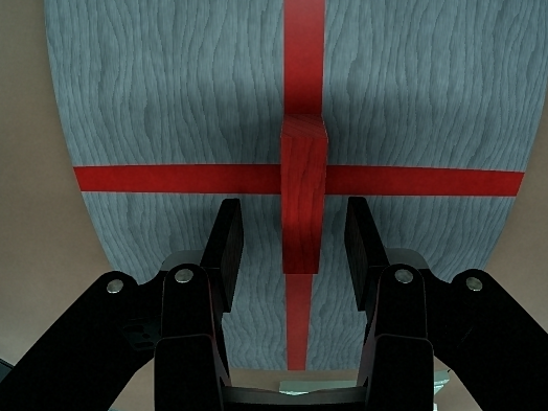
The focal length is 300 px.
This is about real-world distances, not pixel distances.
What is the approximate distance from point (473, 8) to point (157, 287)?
142mm

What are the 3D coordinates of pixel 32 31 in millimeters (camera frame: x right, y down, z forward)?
(-133, -90, 108)

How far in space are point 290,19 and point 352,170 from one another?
6.4cm

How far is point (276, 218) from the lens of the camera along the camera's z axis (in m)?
0.14

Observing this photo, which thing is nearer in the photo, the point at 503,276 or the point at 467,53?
the point at 467,53

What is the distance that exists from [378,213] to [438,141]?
4.2 centimetres

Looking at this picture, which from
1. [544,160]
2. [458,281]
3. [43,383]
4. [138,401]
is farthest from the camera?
[138,401]

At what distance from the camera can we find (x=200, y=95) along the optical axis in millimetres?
106

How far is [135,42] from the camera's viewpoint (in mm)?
95

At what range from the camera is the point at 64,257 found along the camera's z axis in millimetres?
197

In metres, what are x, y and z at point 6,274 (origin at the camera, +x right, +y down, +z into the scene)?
(-0.284, 0.077, 0.228)

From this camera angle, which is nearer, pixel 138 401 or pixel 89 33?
pixel 89 33

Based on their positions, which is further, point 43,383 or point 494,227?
point 494,227

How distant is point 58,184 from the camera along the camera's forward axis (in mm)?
159

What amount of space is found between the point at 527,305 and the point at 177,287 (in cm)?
30.0

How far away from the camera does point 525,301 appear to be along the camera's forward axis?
19.8cm

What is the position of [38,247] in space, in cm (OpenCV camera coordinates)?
(-19.4, 3.6, 19.5)

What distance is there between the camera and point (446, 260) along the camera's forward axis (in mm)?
144

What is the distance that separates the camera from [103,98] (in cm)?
10.8

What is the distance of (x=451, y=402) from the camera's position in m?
0.33

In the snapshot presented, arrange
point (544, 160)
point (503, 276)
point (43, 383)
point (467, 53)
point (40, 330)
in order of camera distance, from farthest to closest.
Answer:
1. point (40, 330)
2. point (503, 276)
3. point (544, 160)
4. point (467, 53)
5. point (43, 383)

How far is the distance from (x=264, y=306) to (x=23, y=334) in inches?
16.13

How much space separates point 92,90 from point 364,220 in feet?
0.39
